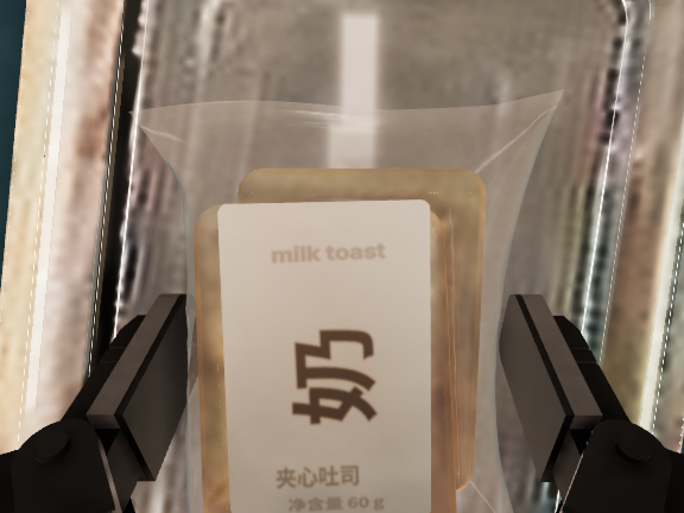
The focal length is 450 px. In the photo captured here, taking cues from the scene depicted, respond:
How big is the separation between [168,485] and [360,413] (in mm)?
83

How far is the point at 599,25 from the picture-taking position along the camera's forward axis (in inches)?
5.21

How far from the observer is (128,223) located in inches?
5.65

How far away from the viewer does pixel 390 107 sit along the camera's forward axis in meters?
0.137

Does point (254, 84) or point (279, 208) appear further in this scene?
point (254, 84)

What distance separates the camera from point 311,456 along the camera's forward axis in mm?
101

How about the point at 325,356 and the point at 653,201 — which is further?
the point at 653,201

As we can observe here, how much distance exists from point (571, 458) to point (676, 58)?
11.3 centimetres

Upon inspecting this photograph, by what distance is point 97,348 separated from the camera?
14.3cm

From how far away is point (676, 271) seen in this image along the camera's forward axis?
0.117 m

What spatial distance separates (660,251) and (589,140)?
3.9 cm

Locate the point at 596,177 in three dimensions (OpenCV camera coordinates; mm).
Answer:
(78, -24, 134)

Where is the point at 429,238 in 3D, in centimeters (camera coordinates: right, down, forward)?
(1.9, -0.4, 9.8)

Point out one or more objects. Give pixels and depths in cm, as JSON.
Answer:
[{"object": "bagged bread", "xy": [409, 257], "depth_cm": 9.8}]

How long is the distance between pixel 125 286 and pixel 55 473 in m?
0.078

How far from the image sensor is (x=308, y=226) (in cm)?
9.9

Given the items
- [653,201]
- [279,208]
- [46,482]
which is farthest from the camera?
[653,201]

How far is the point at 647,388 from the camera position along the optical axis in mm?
120
